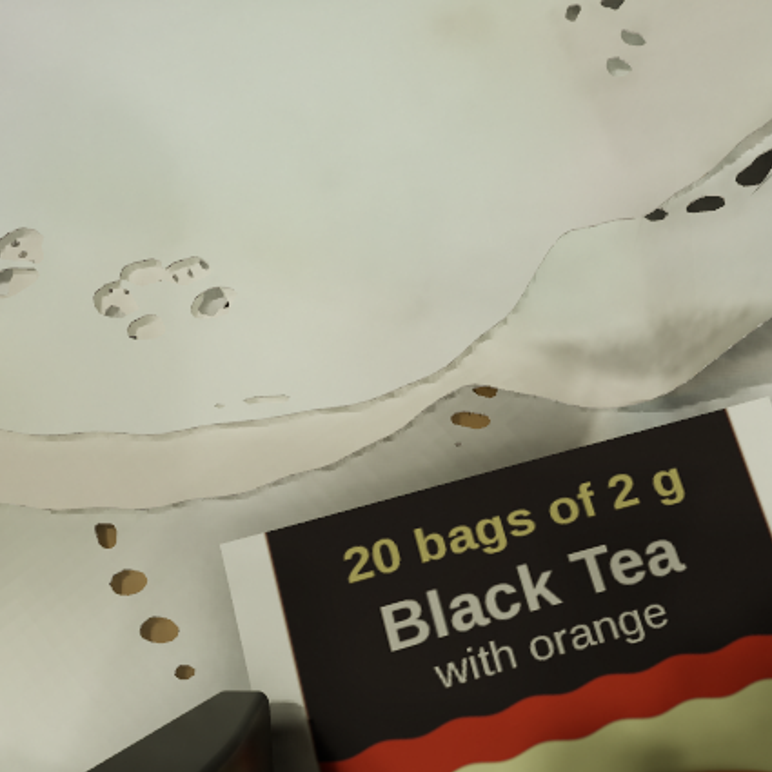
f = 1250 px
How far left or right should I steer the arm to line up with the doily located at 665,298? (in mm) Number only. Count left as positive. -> -10
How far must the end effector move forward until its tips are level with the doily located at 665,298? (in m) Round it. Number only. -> 0.03
